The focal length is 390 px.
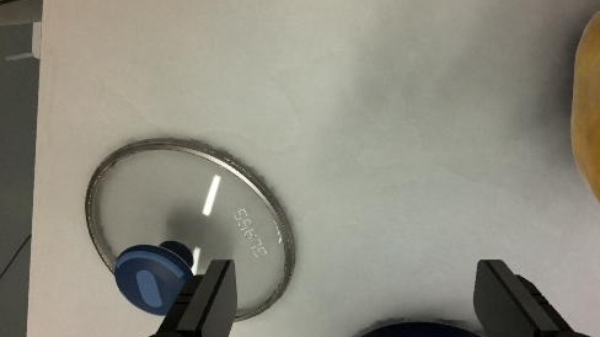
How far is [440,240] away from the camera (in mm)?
264

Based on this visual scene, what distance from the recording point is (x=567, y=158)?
22.0 cm

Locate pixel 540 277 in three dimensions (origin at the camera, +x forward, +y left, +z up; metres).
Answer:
(0.259, -0.167, -0.075)

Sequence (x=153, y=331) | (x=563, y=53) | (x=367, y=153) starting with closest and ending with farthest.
1. (x=563, y=53)
2. (x=367, y=153)
3. (x=153, y=331)

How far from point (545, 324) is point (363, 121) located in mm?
159

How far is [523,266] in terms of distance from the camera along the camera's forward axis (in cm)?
25.8

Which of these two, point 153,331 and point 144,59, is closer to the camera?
point 144,59

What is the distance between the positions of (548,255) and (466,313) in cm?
7.5

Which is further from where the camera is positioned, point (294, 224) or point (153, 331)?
point (153, 331)

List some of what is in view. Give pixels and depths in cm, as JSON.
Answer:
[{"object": "clear glass lid", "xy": [175, 188], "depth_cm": 27.5}]

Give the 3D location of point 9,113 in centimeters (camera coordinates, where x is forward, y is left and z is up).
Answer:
(127.8, 91.0, 17.3)

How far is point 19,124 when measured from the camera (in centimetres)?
128.9

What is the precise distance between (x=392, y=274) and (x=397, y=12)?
18.3cm

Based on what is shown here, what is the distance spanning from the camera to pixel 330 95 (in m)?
0.237

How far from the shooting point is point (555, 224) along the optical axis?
0.787ft

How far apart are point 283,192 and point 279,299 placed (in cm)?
10.2

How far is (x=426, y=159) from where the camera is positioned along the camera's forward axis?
241 mm

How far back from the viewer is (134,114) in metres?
0.275
